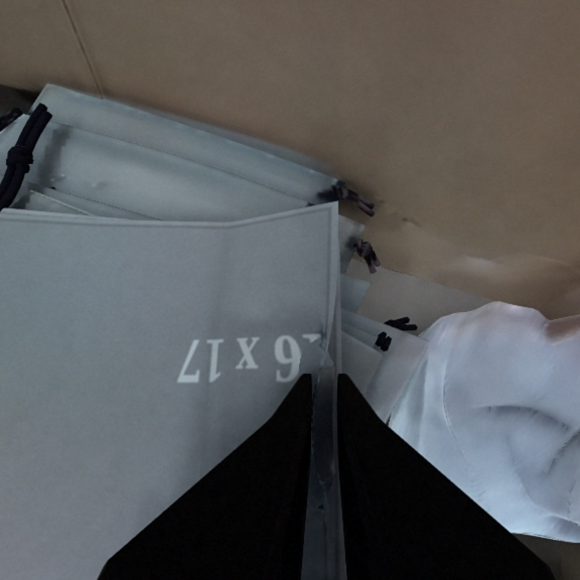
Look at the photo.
The approach-axis offset between the TCP and the grey pouch seen at (18, 170) is 3 inches.
From the hand's current position, the grey pouch seen at (18, 170) is to the left.
In the gripper's camera frame, the direction toward the grey pouch seen at (18, 170) is up.
